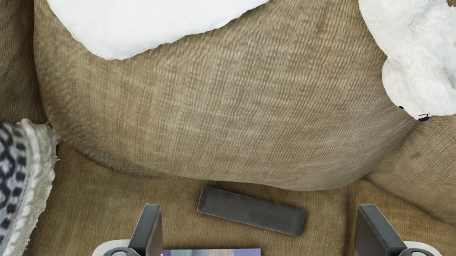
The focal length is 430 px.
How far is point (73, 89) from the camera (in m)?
0.53
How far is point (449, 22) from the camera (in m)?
0.39
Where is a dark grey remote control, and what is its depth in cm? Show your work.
Pixel: (211, 202)
Opposite edges: (200, 198), (303, 224)
Apparent size = sqrt((303 - 200)^2 + (224 - 198)^2) = 106 px
True size: about 18.2 cm
Distance = focal length * true size / apparent size = 430 * 18.2 / 106 = 73.8 cm
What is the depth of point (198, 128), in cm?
52.0
